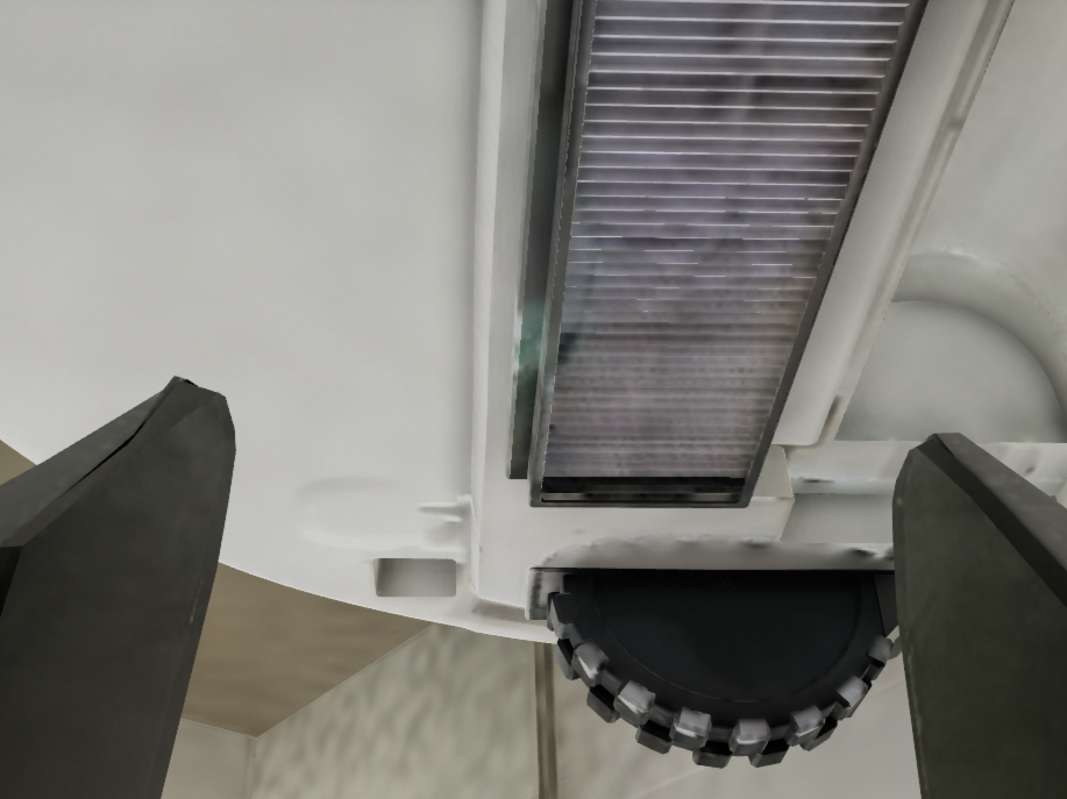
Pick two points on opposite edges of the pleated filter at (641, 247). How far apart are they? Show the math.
True span ~ 4.5 cm
Edges: (520, 239), (836, 261)
Span in the image = sqrt((836 - 520)**2 + (261 - 239)**2) = 317 px
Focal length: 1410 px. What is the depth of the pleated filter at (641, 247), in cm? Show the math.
Depth = focal length * true span / span in the image = 1410 * 4.5 / 317 = 20.0 cm
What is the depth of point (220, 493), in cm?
14.8
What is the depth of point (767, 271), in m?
0.203
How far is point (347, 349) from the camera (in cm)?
25.2
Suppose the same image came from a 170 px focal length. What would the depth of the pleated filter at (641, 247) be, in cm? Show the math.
Depth = focal length * true span / span in the image = 170 * 4.5 / 317 = 2.4 cm
